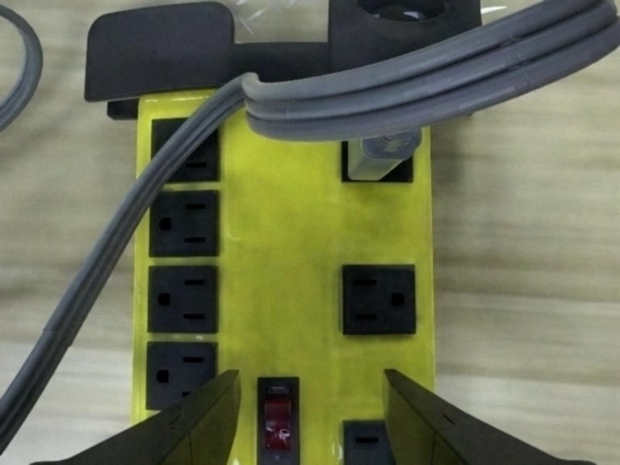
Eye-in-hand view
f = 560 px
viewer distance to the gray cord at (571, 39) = 6.9 centimeters
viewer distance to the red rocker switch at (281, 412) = 20.0 centimeters
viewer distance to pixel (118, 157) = 25.8 centimeters
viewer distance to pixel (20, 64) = 26.4 centimeters
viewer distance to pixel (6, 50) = 26.5 centimeters
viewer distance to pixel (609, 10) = 7.3 centimeters
